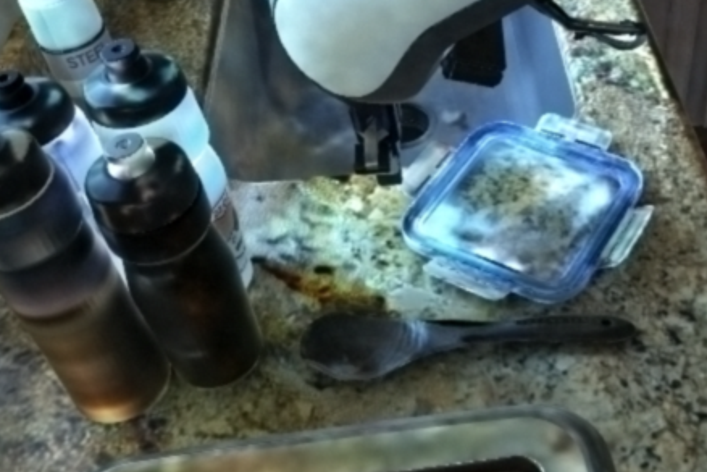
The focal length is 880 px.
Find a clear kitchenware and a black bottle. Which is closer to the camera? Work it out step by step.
Clear kitchenware: at (506, 196), depth: about 77.6 cm
Black bottle: at (165, 269), depth: about 56.7 cm
Comparison: 56.7 < 77.6
Answer: black bottle
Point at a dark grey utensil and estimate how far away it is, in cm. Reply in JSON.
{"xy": [331, 335], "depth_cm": 68.6}
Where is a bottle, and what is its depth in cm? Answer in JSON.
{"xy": [55, 280], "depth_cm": 55.1}
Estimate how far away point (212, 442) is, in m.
0.64
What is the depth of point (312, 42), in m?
0.43
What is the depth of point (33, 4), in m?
0.75
